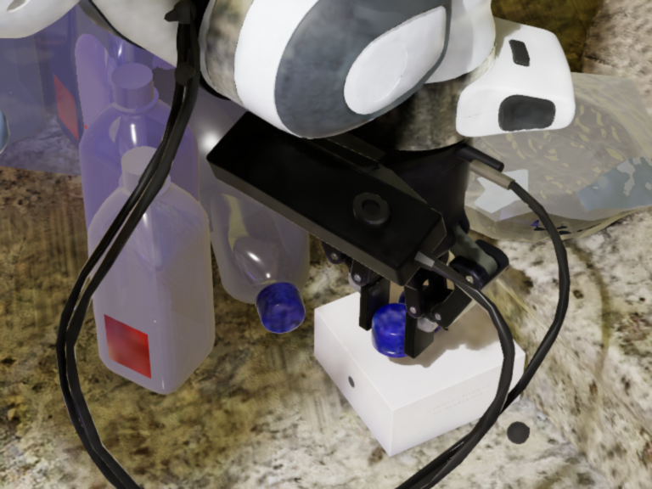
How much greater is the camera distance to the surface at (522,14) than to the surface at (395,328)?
19.5 centimetres
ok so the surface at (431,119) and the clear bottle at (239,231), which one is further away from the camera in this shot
the clear bottle at (239,231)
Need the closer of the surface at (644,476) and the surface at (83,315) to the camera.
the surface at (83,315)
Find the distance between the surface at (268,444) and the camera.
114.2 centimetres
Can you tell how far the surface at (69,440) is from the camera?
114.3 centimetres
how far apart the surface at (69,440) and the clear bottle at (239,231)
17.9 centimetres
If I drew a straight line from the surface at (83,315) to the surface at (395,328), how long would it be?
31.2 centimetres
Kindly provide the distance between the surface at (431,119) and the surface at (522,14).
37.0 centimetres
